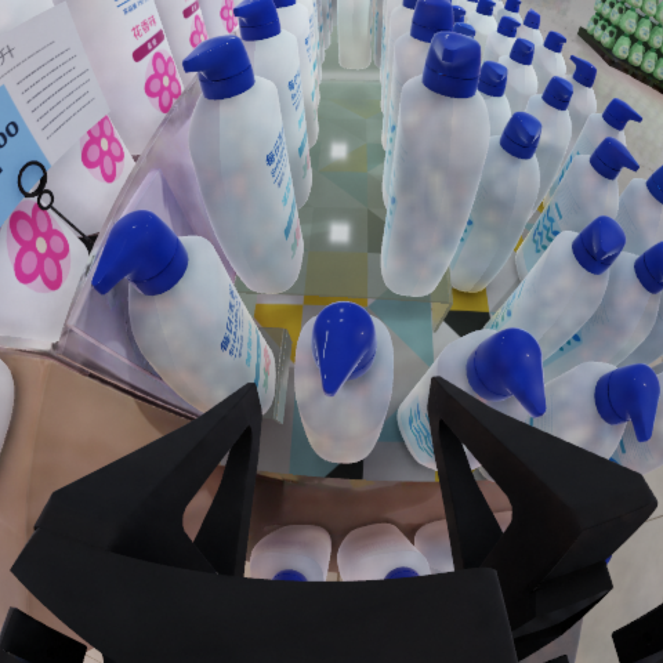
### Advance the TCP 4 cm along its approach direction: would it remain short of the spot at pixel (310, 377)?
Yes

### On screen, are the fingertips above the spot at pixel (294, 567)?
Yes.

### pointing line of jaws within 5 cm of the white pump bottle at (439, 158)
No

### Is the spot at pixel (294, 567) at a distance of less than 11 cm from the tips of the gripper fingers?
No

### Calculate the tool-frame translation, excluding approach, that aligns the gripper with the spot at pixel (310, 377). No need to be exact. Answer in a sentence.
The alignment correction needed for the spot at pixel (310, 377) in the gripper's own frame is 2 cm left and 5 cm down.

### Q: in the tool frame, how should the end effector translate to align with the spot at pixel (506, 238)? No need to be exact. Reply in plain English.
Needs 17 cm right and 0 cm up to point at the spot at pixel (506, 238).

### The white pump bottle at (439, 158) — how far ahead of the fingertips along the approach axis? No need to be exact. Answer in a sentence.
That'd be 13 cm.

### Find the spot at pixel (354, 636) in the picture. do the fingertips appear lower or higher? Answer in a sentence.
The fingertips are higher in the picture.

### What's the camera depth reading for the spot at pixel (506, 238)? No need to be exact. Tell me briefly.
32 cm.

